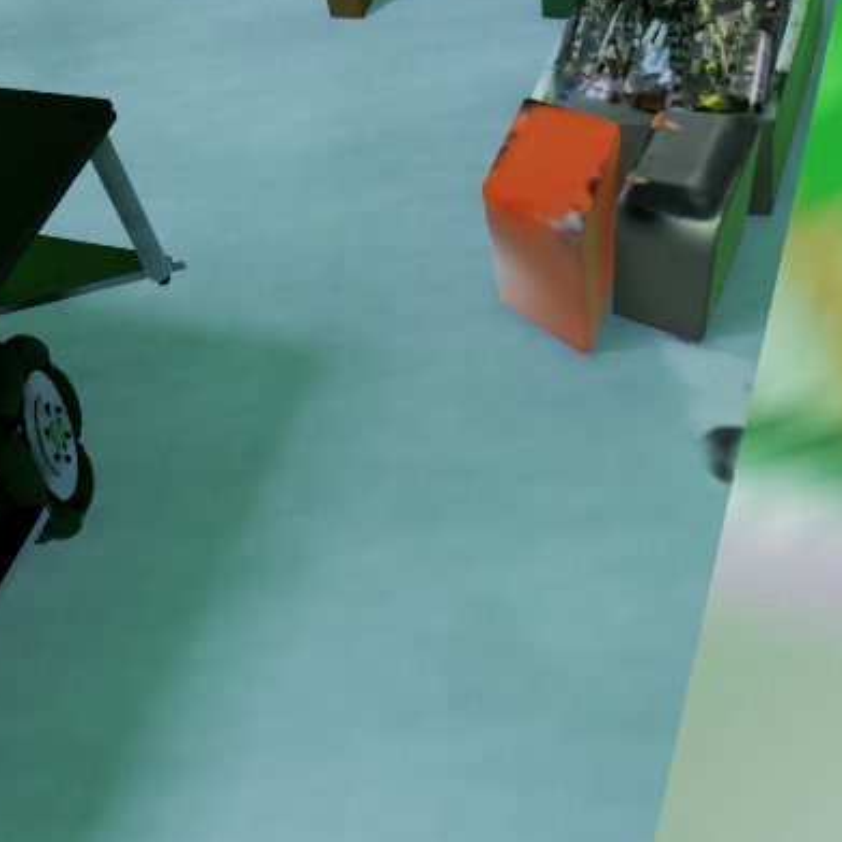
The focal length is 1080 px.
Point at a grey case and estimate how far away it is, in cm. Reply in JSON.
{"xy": [668, 188], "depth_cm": 87.6}
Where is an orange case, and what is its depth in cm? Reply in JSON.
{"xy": [567, 197], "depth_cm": 87.3}
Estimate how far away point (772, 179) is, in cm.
98.6
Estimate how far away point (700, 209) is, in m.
0.856
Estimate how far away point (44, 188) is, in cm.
73.1
